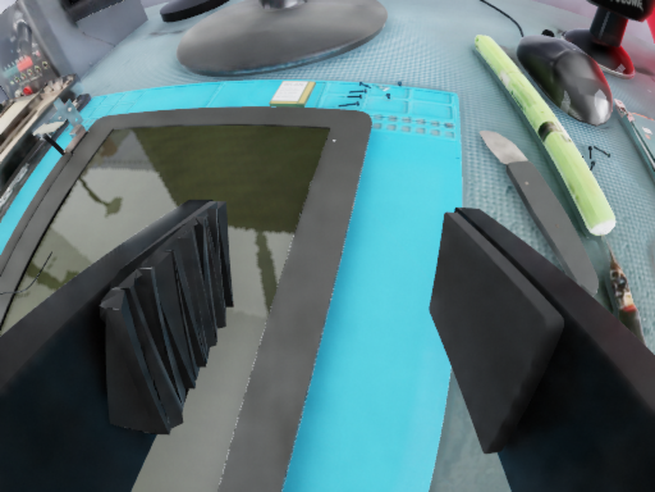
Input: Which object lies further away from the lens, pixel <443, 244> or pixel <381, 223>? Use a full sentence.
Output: Out of pixel <443, 244> and pixel <381, 223>, the one further from the camera is pixel <381, 223>.
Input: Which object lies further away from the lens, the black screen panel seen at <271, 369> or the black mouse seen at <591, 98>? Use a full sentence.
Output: Out of the black screen panel seen at <271, 369> and the black mouse seen at <591, 98>, the one further from the camera is the black mouse.
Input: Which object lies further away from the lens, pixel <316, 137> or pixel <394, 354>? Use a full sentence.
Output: Out of pixel <316, 137> and pixel <394, 354>, the one further from the camera is pixel <316, 137>.
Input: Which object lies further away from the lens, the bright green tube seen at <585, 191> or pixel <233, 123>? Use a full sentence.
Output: Out of the bright green tube seen at <585, 191> and pixel <233, 123>, the one further from the camera is pixel <233, 123>.
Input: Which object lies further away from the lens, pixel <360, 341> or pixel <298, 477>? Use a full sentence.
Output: Out of pixel <360, 341> and pixel <298, 477>, the one further from the camera is pixel <360, 341>.
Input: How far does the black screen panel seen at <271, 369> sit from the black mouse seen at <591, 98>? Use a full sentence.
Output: The distance of the black mouse seen at <591, 98> from the black screen panel seen at <271, 369> is about 28.0 cm.
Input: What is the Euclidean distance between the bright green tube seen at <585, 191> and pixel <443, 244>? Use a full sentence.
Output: The actual distance between the bright green tube seen at <585, 191> and pixel <443, 244> is close to 13.7 cm.
